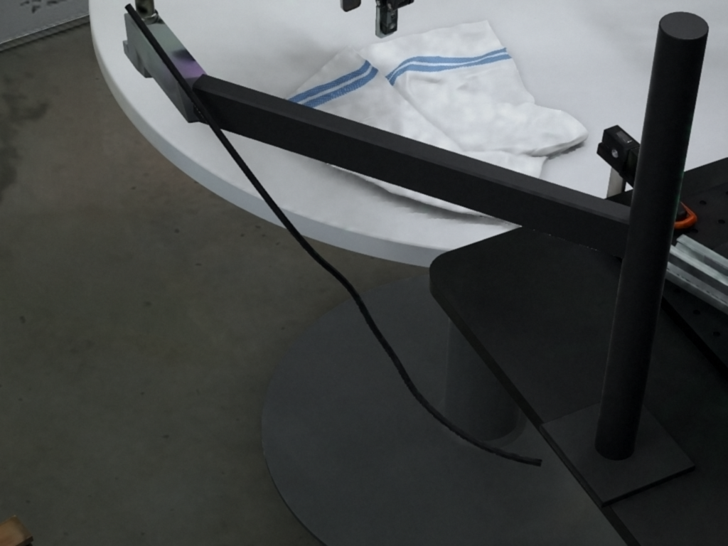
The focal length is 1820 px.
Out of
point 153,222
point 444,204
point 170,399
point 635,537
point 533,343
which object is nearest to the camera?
point 635,537

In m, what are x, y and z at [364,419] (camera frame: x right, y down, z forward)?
(0.000, 0.194, 2.422)

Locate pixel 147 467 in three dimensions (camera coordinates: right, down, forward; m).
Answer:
(-0.282, 0.253, 2.374)

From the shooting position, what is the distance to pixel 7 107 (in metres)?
2.941

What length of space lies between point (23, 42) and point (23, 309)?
0.653 m

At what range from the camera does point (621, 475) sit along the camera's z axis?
1231 mm

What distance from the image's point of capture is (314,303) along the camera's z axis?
260.5cm

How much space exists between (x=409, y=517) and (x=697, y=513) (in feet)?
3.633

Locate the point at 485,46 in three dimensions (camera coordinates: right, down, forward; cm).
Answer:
(12.3, -22.9, 184.6)

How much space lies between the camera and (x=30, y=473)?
2.366 metres

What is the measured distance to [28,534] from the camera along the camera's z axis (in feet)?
5.026

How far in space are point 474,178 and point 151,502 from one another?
4.209ft

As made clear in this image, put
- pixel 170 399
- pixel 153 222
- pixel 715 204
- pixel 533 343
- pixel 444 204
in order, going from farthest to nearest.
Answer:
pixel 153 222 → pixel 170 399 → pixel 444 204 → pixel 715 204 → pixel 533 343

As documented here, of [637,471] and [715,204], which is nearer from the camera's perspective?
[637,471]

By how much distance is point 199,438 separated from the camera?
241.2cm

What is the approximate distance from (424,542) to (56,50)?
1.212 metres

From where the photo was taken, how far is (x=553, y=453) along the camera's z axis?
2378mm

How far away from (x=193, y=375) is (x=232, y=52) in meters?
0.754

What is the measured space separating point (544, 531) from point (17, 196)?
1.003 meters

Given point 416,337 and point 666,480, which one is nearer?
point 666,480

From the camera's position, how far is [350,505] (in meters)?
2.315

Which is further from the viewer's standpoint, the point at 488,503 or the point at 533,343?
the point at 488,503

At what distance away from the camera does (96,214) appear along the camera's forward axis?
9.012 feet
